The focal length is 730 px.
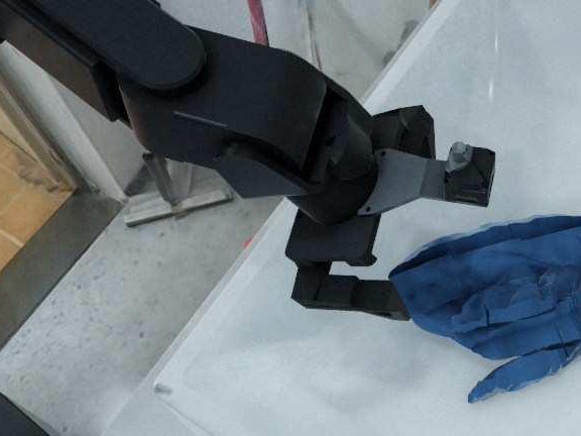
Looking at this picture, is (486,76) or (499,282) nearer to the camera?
(499,282)

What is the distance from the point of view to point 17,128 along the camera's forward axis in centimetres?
171.2

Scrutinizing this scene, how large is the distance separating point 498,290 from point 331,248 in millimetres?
183

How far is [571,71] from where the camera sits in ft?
2.317

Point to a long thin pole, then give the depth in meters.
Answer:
[302,6], 1.147 meters

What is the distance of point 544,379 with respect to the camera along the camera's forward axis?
0.603 metres

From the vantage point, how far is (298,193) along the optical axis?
41.1 cm

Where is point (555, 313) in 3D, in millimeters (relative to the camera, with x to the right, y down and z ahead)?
(213, 77, 587)

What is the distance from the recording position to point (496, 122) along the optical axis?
73.5 cm

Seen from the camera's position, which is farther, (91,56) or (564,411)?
(564,411)

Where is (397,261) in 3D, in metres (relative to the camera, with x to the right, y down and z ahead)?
(0.101, 0.041, 0.682)

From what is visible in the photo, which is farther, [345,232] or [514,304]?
[514,304]

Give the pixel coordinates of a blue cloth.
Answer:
[549, 293]

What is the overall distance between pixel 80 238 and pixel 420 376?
1338mm

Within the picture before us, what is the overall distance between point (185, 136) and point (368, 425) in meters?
0.290

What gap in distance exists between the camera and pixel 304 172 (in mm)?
425

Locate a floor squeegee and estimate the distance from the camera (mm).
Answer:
(183, 206), 1755 mm

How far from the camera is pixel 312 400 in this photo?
0.583 m

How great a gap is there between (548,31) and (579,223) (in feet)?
0.664

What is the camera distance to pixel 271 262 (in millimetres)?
588
